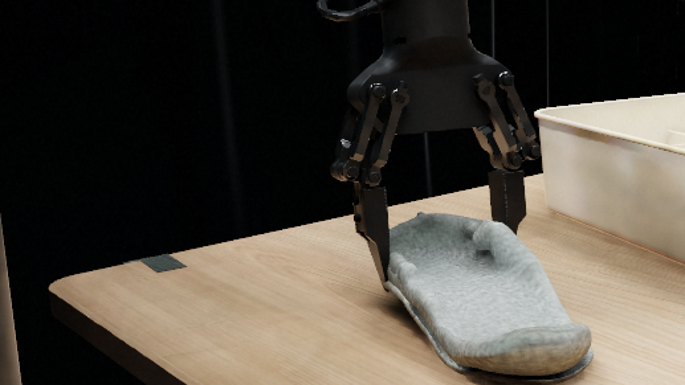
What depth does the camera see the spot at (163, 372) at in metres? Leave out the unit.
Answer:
0.55
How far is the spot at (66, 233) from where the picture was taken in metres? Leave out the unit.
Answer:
1.74
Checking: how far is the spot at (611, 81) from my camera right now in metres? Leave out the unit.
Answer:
2.12
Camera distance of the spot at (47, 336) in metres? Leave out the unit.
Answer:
1.73
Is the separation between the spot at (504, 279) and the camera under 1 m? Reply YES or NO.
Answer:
YES
